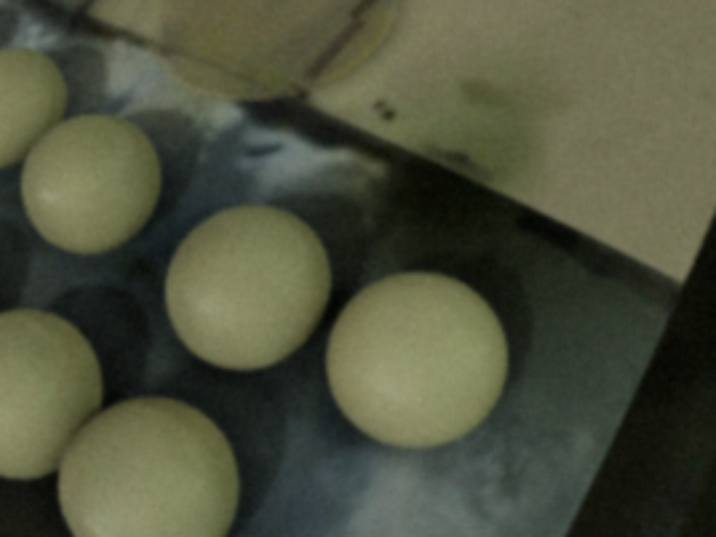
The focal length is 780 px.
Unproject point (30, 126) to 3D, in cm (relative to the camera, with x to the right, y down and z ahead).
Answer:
(-14.0, -6.2, 31.0)

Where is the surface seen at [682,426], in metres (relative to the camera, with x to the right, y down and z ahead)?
(0.485, 0.233, 1.076)

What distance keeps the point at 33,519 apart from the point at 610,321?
0.723 feet

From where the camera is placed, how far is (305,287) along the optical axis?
254 mm

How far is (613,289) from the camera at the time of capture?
0.916 ft

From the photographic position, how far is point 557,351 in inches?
10.57

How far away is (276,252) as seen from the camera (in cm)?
25.1

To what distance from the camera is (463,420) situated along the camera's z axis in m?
0.233

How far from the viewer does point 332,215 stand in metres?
0.302

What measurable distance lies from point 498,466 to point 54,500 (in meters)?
0.155

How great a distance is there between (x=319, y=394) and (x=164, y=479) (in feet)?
0.227

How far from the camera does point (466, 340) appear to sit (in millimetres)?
233

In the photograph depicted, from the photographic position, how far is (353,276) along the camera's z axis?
28.8 cm

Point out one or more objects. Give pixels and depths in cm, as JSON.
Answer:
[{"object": "translucent round disc", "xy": [327, 12], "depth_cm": 35.9}]

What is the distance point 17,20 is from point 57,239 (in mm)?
170
